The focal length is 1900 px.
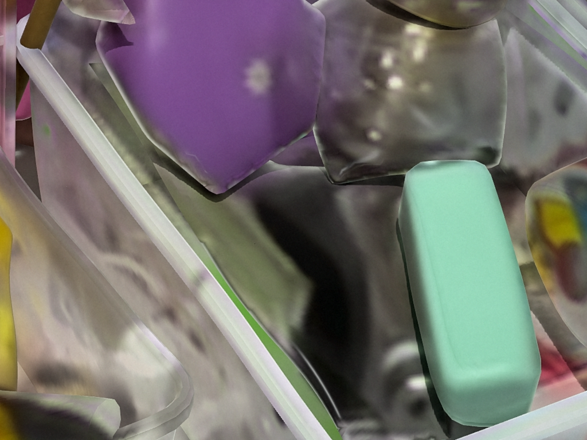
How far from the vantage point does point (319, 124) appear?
1.762ft

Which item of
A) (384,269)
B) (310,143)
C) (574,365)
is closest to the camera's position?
(384,269)

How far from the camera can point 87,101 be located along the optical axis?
1.811 feet

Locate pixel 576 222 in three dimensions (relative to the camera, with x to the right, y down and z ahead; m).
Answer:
(0.076, 0.001, 0.510)

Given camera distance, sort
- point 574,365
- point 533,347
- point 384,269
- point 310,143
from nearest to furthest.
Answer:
point 533,347 → point 384,269 → point 574,365 → point 310,143

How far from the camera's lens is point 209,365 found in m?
0.476

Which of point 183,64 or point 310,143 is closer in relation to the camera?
point 183,64

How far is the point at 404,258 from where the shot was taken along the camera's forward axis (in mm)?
508

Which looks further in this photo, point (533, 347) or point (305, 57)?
point (305, 57)

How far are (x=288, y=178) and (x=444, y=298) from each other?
7.3 centimetres

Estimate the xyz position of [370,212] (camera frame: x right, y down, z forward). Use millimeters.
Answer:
(21, -2, 519)

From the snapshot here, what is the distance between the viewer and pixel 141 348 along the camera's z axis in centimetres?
43.5

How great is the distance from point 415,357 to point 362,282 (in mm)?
24

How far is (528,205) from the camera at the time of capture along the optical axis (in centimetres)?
52.4

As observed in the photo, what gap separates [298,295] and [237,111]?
2.43 inches

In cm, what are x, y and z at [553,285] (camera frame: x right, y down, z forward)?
(7.2, 1.8, 52.6)

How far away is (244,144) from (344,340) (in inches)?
2.60

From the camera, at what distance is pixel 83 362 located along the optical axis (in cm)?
47.6

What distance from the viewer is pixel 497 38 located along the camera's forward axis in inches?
21.72

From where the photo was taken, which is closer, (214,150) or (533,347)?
(533,347)

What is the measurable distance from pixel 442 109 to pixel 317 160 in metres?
0.069

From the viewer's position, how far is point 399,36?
540mm
